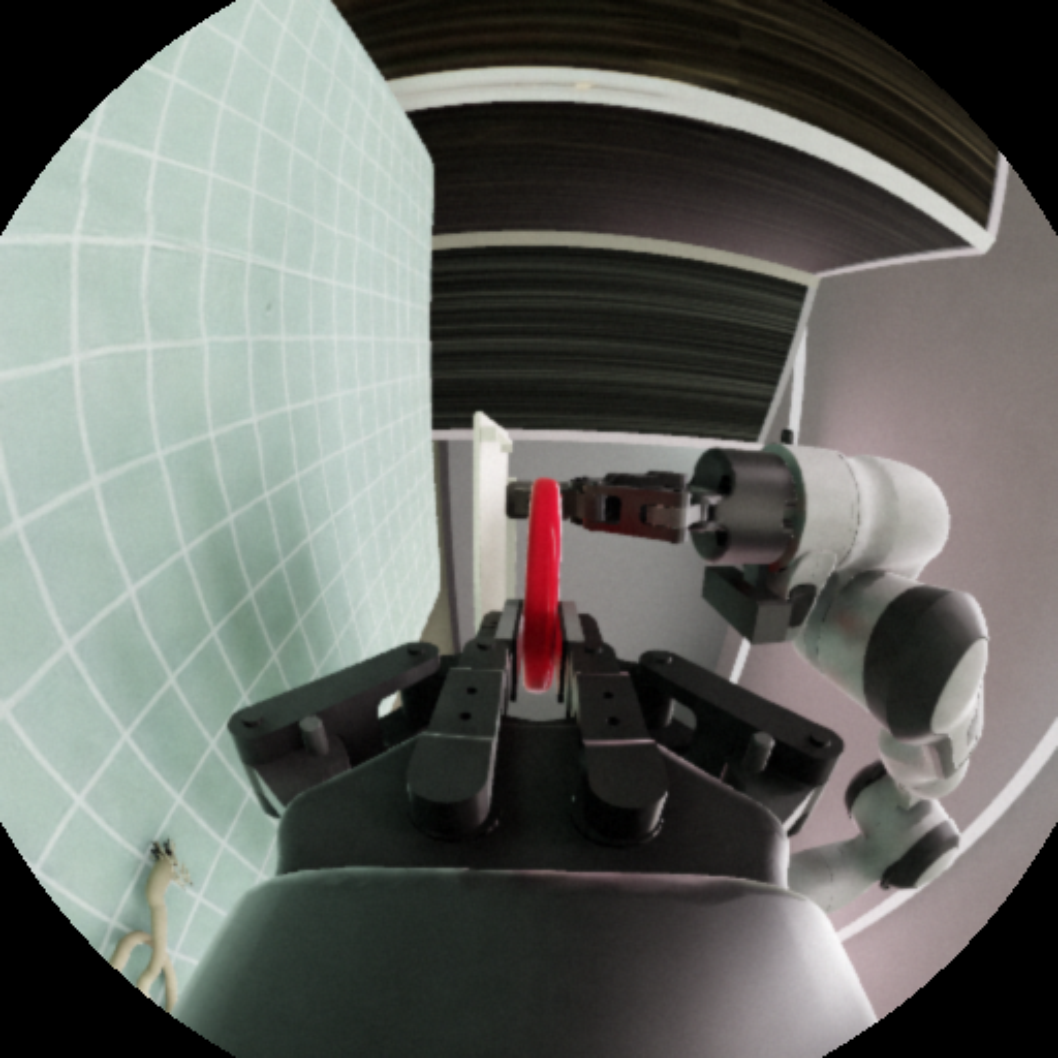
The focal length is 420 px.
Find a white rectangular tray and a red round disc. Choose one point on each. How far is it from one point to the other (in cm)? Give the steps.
White rectangular tray: at (484, 428), depth ≈ 15.1 cm
Red round disc: at (536, 623), depth ≈ 14.2 cm
Difference across the image ≈ 7.2 cm
Depth difference = 15.1 − 14.2 = 0.9 cm
Straight-line distance = √(difference across the image² + depth difference²) = √(7.2² + 0.9²) = 7.3 cm
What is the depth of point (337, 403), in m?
0.309
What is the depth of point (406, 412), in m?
0.483
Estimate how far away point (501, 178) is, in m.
0.607
